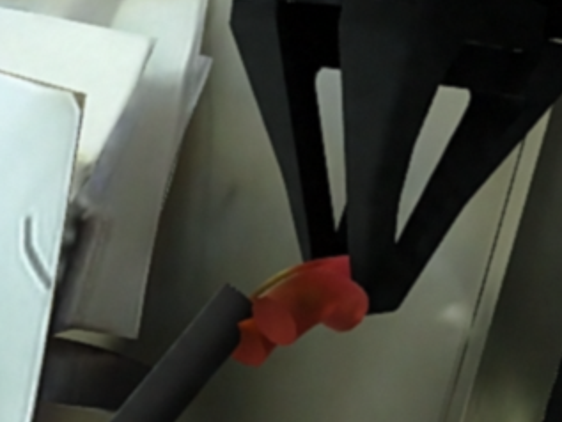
**Question:** Estimate, in the real 3D scene, the distance from the point at column 31, row 398 to the point at column 190, row 16. Answer in mm. Number only.
**Answer:** 206

**Question:** camera to the point at column 530, row 87 distance pls
Answer in mm. Number only.
**Answer:** 202

**Question:** What distance is the point at column 561, row 16 from the camera at (mm)? Number only.
**Answer:** 195

**Question:** Distance of the point at column 561, row 16 relative to the point at column 57, row 41 (mm)? Number only.
**Answer:** 234

**Question:** From the camera, how far is the point at column 128, row 11 (mm)? Number only.
**Answer:** 404

**Question:** How far would I have to move to get from the point at column 530, row 87 to the point at column 128, row 11 in a straight line (mm)? Number only.
**Answer:** 251

**Question:** Looking at this photo, what's the depth of the point at column 31, row 398 (mm)? Number only.
**Answer:** 256

**Question:** What's the depth of the point at column 353, row 132 in this frame (mm)? Number only.
**Answer:** 188

